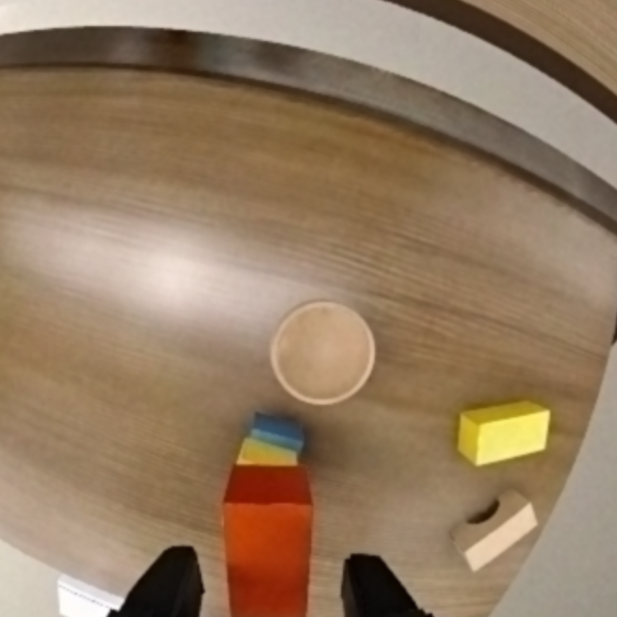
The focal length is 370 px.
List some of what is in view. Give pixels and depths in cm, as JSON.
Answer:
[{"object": "natural wood arch block", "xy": [466, 543], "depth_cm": 21.7}, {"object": "blue block", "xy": [291, 433], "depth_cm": 20.2}, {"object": "long yellow block", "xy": [521, 425], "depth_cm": 21.0}, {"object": "red block", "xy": [256, 500], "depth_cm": 10.7}, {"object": "cup", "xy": [325, 347], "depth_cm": 19.9}]

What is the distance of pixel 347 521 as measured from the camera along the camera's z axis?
231 mm

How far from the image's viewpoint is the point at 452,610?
0.24 meters

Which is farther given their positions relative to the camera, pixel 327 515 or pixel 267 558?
pixel 327 515

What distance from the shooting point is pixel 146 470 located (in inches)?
8.56

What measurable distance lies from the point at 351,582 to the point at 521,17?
0.673 feet

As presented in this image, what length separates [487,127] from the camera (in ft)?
0.75

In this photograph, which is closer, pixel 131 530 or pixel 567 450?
pixel 131 530

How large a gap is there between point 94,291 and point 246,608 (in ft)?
0.66

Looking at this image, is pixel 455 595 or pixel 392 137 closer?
pixel 392 137

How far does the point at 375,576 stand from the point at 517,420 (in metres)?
0.16

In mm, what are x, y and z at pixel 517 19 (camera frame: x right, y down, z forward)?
(80, -105, 93)

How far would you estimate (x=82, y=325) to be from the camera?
0.21 m

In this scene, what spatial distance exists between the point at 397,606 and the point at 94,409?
216 mm

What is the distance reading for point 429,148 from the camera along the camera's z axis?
0.743 ft

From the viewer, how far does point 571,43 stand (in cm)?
9.5

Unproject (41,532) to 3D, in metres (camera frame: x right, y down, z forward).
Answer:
(-0.217, 0.188, 0.211)

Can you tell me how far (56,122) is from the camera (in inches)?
7.96
